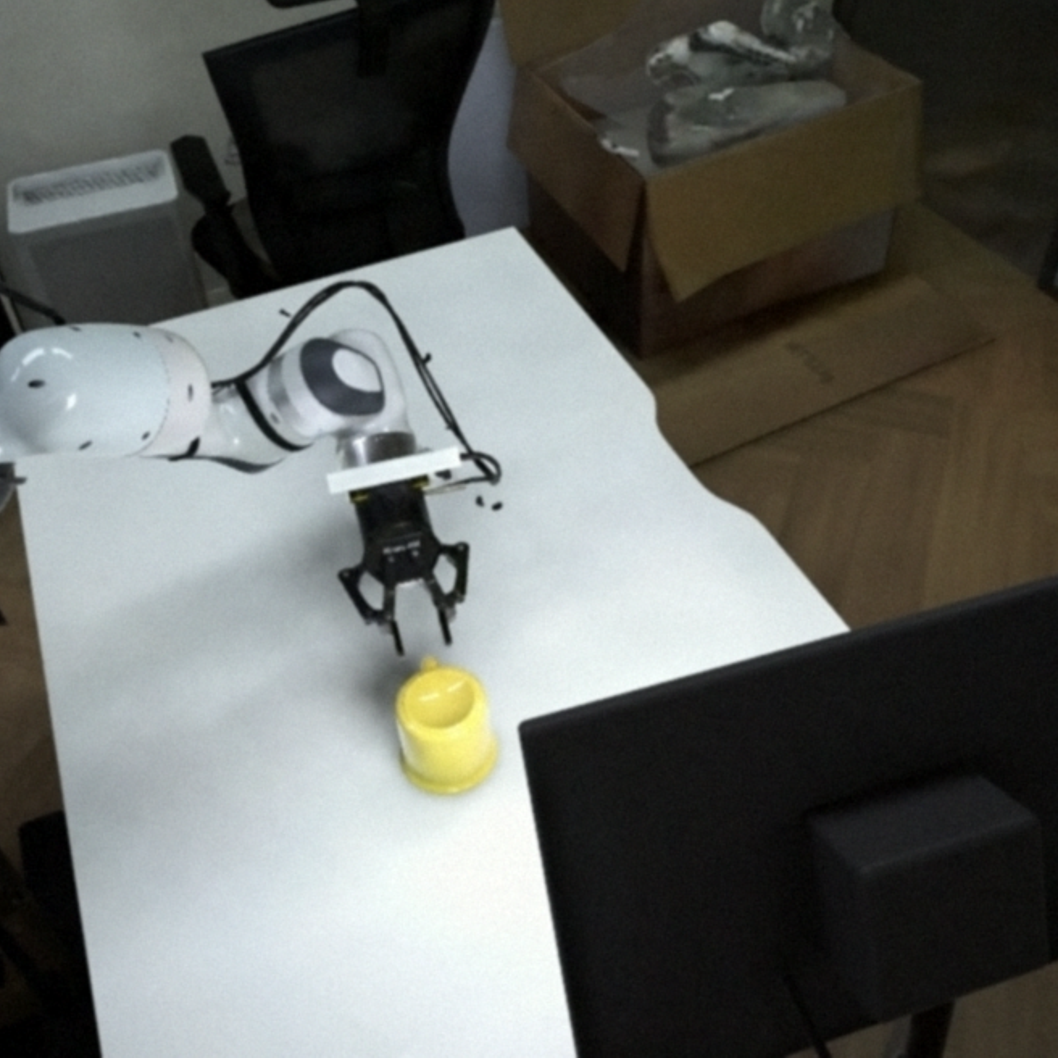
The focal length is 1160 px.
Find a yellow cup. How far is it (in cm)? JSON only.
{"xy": [439, 728], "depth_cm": 105.7}
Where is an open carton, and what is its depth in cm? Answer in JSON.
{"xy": [786, 145], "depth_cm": 252.0}
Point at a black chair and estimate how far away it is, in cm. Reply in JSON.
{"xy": [315, 181], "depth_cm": 204.3}
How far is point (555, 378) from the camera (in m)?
1.565
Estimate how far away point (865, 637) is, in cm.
54.1
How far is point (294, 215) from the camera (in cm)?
207.5
